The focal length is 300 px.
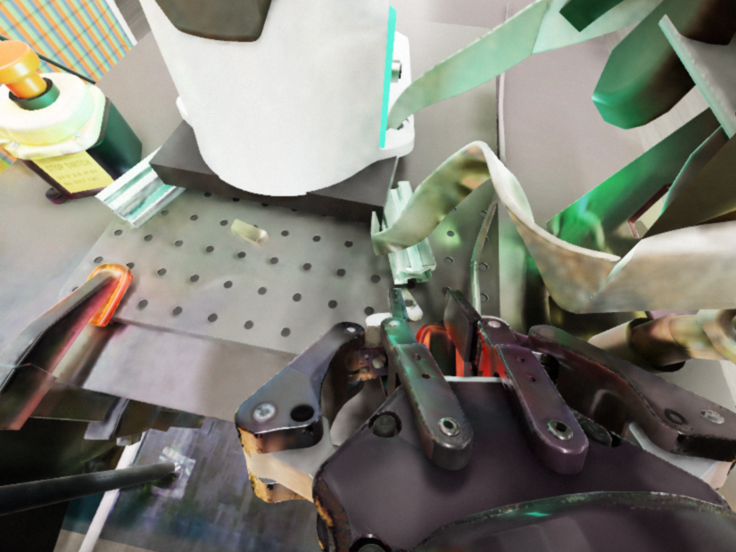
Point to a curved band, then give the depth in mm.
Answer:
[715,203], 64 mm

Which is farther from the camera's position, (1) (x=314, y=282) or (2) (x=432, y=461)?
(1) (x=314, y=282)

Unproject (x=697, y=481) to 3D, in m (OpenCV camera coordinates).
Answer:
(0.072, 0.045, 0.068)

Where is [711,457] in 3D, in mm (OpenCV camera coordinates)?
(85, 45, 77)

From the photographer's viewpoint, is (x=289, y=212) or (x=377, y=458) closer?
(x=377, y=458)

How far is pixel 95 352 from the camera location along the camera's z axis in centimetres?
20.1

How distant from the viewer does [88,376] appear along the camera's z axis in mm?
194

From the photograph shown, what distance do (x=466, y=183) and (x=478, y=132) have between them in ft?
0.59

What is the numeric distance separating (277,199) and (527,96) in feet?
1.06

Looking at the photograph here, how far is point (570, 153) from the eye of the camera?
0.30m

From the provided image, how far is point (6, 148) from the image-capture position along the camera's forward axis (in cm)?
21.3

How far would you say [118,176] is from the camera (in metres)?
0.26

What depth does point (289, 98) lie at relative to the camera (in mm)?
153

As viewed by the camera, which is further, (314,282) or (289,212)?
(289,212)

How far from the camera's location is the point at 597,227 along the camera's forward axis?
179mm

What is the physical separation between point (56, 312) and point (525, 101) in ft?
1.51

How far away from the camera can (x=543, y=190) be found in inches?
11.05

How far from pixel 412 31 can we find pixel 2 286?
1.619ft
